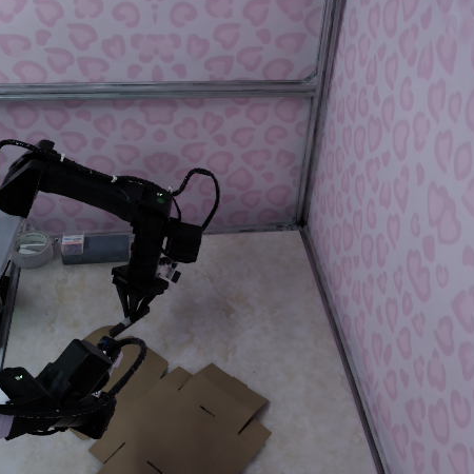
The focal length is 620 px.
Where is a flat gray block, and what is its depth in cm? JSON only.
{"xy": [91, 251], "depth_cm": 151.2}
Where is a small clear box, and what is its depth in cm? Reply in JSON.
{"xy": [75, 247], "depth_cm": 149.1}
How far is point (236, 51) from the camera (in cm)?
140.3
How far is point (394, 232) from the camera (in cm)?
112.3
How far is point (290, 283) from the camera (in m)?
1.507
